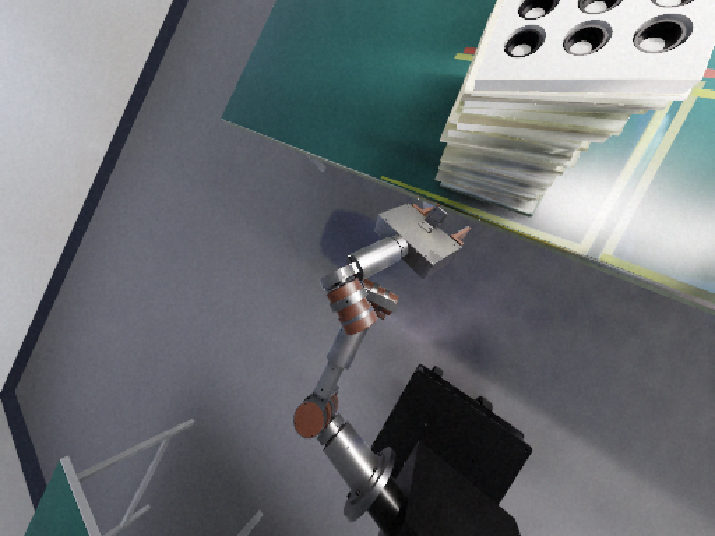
Determine whether point 661,16 is positioned farther from the camera than point 347,434. Answer in JSON. -> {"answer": false}
Determine whether point 414,228 is positioned farther from the camera than point 409,402. Answer in JSON. -> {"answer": false}
Determine whether point 633,74 is positioned farther from the camera than point 359,497. Answer in JSON. -> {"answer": false}
Say whether point 441,511 is located less than 100 centimeters from the camera that shot this. Answer in JSON. -> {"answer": true}
what's the real distance point 347,434 to point 633,74
(in cm) Answer in JSON. -> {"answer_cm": 82.1}
